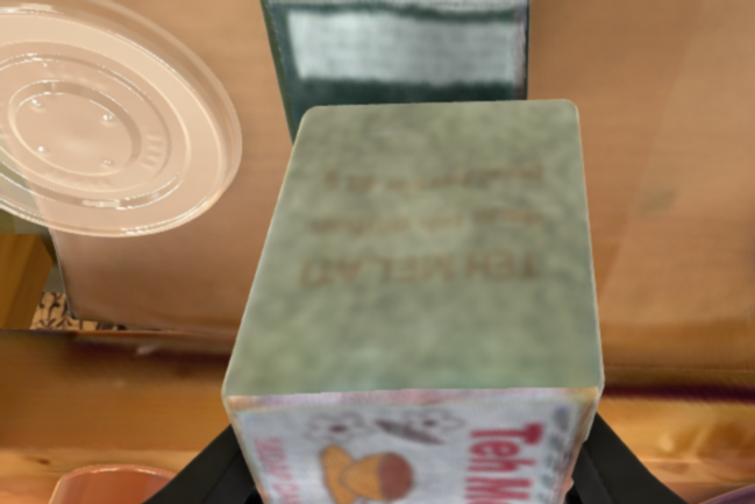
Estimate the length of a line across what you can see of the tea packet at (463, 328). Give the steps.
Real span ≈ 5.0 cm
Opposite edges: (239, 328), (599, 328)
Span in pixels = 599 - 239 = 360 px
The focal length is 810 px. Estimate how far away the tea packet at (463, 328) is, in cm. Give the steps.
Depth = focal length · real span / span in pixels = 810 · 5.0 / 360 = 11.2 cm
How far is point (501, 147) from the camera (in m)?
0.134
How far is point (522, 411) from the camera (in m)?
0.109
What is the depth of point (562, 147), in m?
0.133
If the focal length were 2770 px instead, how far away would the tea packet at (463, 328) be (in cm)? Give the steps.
Depth = focal length · real span / span in pixels = 2770 · 5.0 / 360 = 38.5 cm
